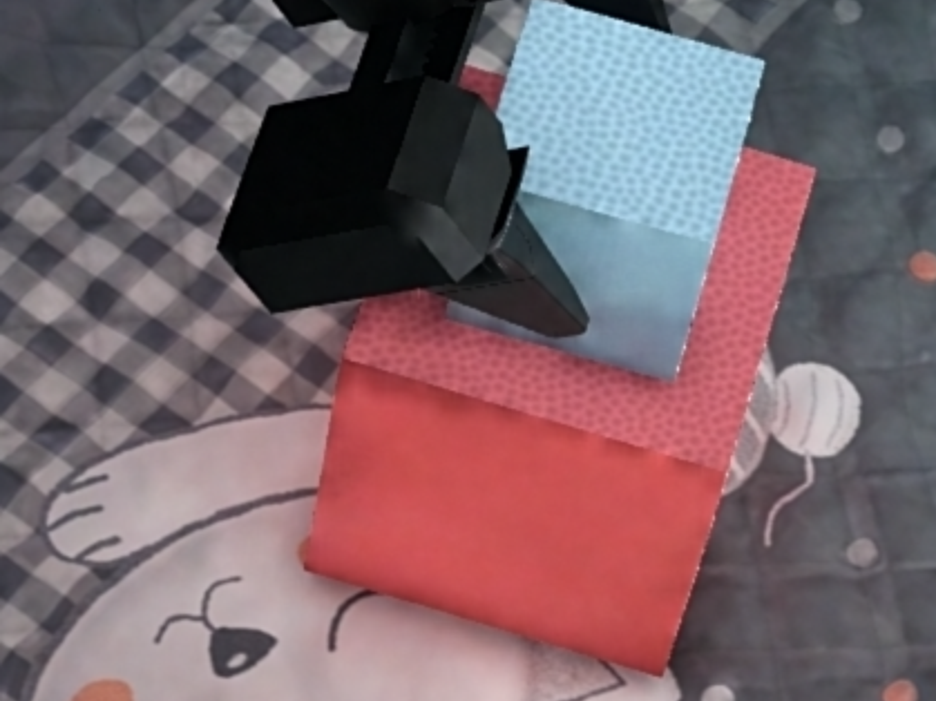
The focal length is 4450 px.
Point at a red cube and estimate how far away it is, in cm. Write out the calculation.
Location: (535, 536)
Opposite edges: (360, 309), (741, 423)
Span in pixels = sqrt((741 - 360)**2 + (423 - 309)**2) = 398 px
Actual span ~ 9.9 cm
Distance from the camera = focal length * actual span / span in pixels = 4450 * 9.9 / 398 = 110.7 cm
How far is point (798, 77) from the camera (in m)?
1.305
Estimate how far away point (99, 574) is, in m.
1.163
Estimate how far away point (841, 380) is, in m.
1.241
